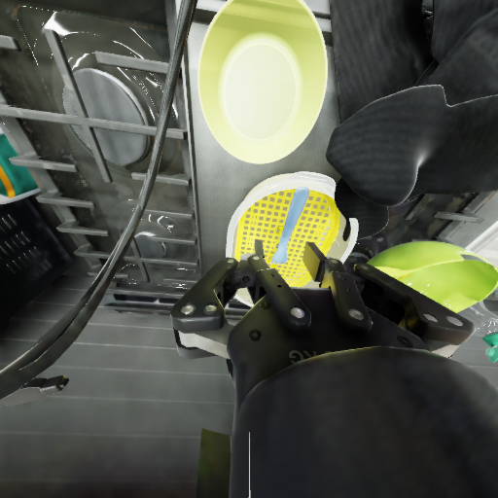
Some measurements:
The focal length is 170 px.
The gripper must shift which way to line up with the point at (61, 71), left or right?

left

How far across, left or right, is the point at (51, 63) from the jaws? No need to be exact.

About 30 cm to the left.

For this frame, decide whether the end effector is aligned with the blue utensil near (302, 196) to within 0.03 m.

nope

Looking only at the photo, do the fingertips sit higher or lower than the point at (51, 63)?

The fingertips are lower in the photo.

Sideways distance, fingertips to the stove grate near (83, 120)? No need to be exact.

Around 23 cm to the left.

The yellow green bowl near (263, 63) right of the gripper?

nope

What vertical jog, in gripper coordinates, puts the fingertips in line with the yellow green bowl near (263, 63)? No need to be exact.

Go 17 cm up.

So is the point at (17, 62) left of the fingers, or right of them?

Left for the point at (17, 62).

